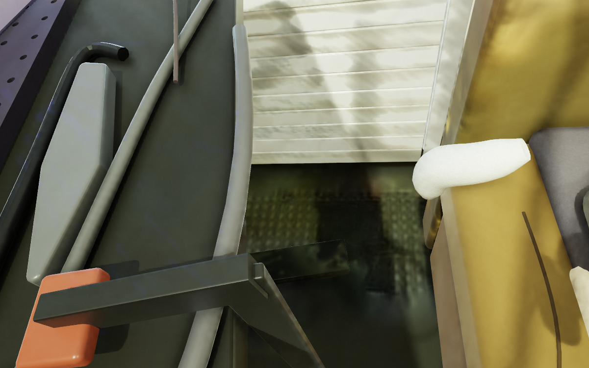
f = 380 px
(1) What distance is the spot at (133,236) from the camera at? Use a full sentence.
Solution: The spot at (133,236) has a depth from the camera of 7.3 inches.
(2) which of the thin brownish-pink rod at (176,59) and the spot at (125,158) does the camera see from farther away
Use a full sentence.
Solution: Comparing the spot at (125,158) and the thin brownish-pink rod at (176,59), the more distant object is the thin brownish-pink rod at (176,59).
(3) What's the length of the vector from the spot at (165,348) to the thin brownish-pink rod at (176,59)? Use a full sentence.
Solution: The estimated distance from the thin brownish-pink rod at (176,59) to the spot at (165,348) is 7.0 inches.
